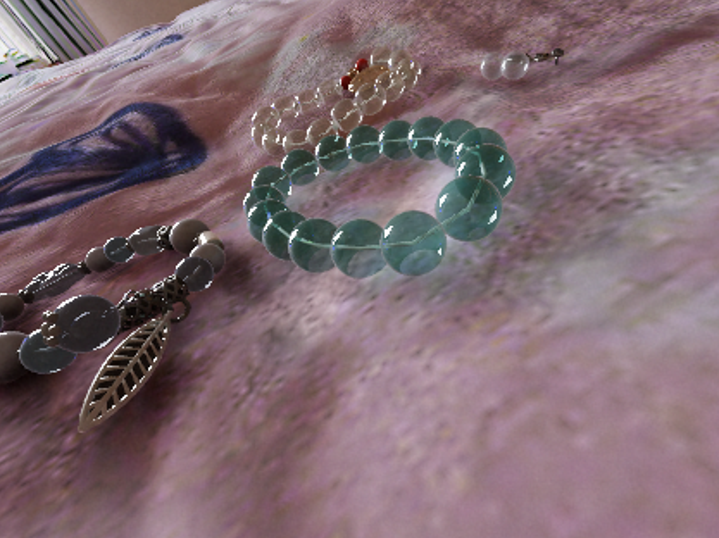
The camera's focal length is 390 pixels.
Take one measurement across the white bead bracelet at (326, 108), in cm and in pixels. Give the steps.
Real size ≈ 6.9 cm
Opposite edges: (255, 144), (418, 62)
Size in the image = √((418 - 255)² + (144 - 62)²) = 182 px
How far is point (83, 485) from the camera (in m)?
0.054
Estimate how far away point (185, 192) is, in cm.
14.1
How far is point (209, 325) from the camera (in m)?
0.076
